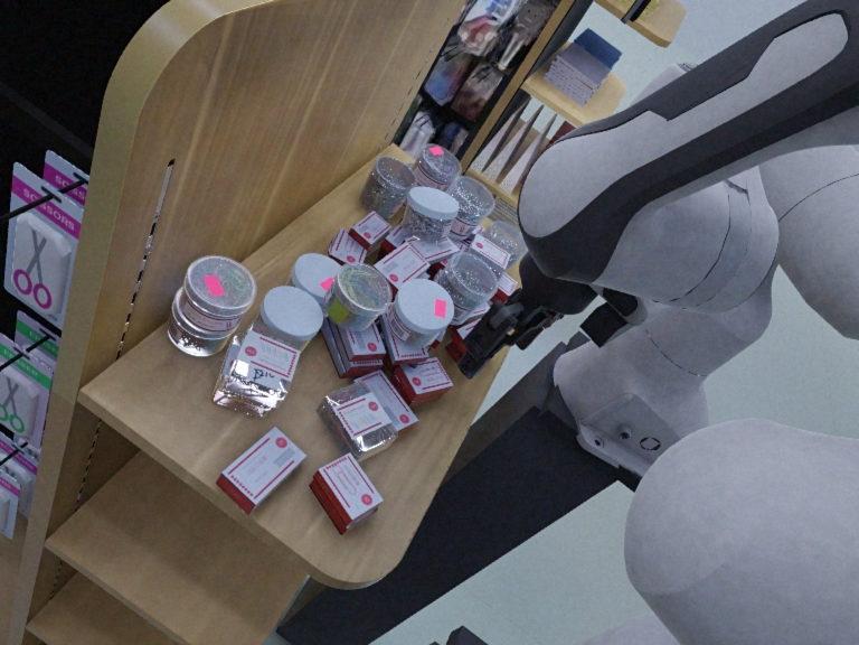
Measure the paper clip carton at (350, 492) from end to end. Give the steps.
True size ≈ 5.4 cm
Endpoints: (331, 462), (365, 515)
Size in the image = √((365 - 331)² + (515 - 462)²) = 63 px
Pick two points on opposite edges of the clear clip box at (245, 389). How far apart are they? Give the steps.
True size ≈ 5.0 cm
Endpoints: (226, 379), (277, 406)
Size in the image = √((277 - 226)² + (406 - 379)²) = 58 px
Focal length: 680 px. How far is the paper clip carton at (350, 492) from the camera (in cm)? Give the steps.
Distance from the camera = focal length · true size / size in the image = 680 · 5.4 / 63 = 58.3 cm
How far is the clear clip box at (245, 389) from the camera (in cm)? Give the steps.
Distance from the camera = focal length · true size / size in the image = 680 · 5.0 / 58 = 58.6 cm
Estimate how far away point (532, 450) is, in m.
0.859
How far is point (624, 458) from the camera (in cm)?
80.2
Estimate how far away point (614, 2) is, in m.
1.813
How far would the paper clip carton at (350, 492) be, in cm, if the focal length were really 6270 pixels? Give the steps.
Distance from the camera = focal length · true size / size in the image = 6270 · 5.4 / 63 = 537.4 cm
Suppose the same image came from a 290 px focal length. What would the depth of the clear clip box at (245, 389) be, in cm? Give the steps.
Distance from the camera = focal length · true size / size in the image = 290 · 5.0 / 58 = 25.0 cm
